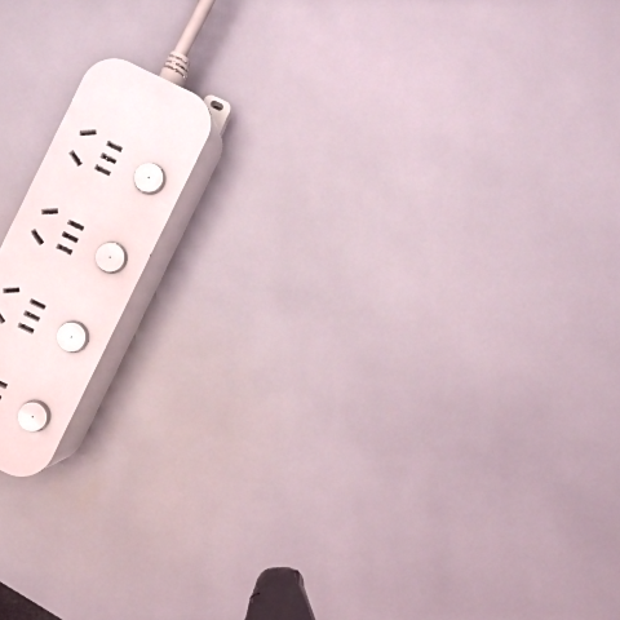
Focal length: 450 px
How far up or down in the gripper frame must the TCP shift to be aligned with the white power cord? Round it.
14 centimetres up
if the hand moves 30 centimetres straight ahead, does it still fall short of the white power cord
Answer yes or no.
no
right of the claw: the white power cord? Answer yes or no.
no
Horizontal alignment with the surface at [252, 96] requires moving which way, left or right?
left
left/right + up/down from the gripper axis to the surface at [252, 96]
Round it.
1 centimetre left, 11 centimetres up
